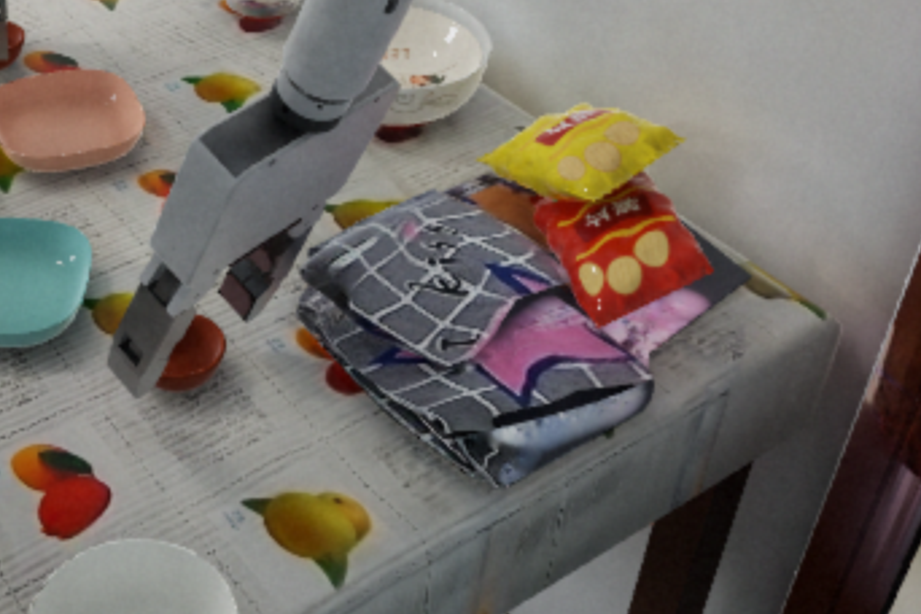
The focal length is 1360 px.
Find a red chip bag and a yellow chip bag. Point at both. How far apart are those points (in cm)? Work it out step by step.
Red chip bag: at (615, 246), depth ≈ 110.3 cm
Yellow chip bag: at (623, 144), depth ≈ 114.3 cm
Gap across the image ≈ 8.4 cm
Depth gap = 114.3 − 110.3 = 4.0 cm
Total distance = √(gap across the image² + depth gap²) = √(8.4² + 4.0²) = 9.3 cm
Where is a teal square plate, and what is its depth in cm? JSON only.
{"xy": [33, 292], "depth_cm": 113.3}
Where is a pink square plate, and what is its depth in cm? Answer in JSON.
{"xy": [106, 103], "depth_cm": 136.9}
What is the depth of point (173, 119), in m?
1.361
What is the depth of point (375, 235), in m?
1.148
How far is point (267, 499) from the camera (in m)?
0.965
